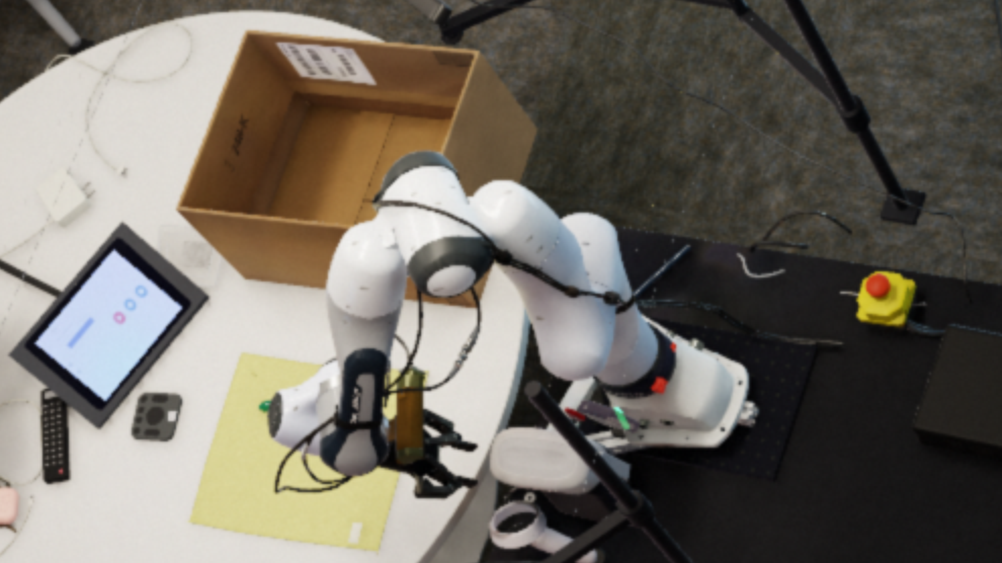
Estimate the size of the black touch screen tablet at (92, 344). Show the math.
Real size ≈ 30.2 cm
Endpoints: (53, 392), (165, 258)
Apparent size = √((165 − 53)² + (392 − 258)²) = 175 px
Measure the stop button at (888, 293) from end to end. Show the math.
Real size ≈ 8.9 cm
Endpoints: (880, 329), (894, 273)
Apparent size = √((894 − 880)² + (329 − 273)²) = 58 px
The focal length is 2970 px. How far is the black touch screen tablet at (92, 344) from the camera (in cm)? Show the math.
Depth = focal length × real size / apparent size = 2970 × 30.2 / 175 = 512.5 cm
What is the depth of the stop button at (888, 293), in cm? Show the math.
Depth = focal length × real size / apparent size = 2970 × 8.9 / 58 = 455.7 cm
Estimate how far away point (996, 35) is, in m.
5.685
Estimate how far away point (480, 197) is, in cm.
407.9
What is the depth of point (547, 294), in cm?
419.0
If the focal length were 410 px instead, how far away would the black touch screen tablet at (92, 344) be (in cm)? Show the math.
Depth = focal length × real size / apparent size = 410 × 30.2 / 175 = 70.8 cm
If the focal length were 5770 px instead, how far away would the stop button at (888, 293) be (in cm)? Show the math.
Depth = focal length × real size / apparent size = 5770 × 8.9 / 58 = 885.4 cm
